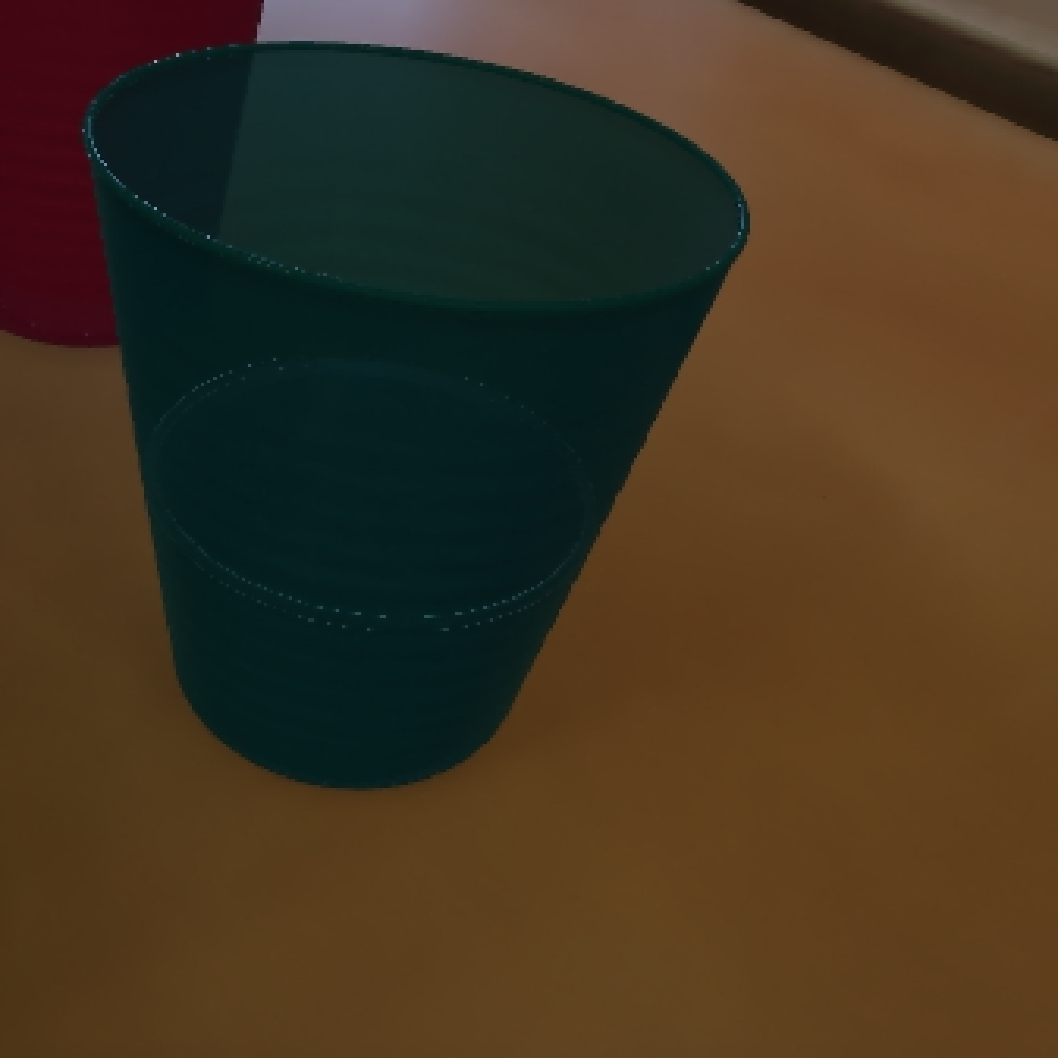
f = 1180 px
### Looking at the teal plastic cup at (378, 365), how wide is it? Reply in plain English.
About 6.2 cm.

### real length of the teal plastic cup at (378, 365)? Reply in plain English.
Probably 9.2 cm.

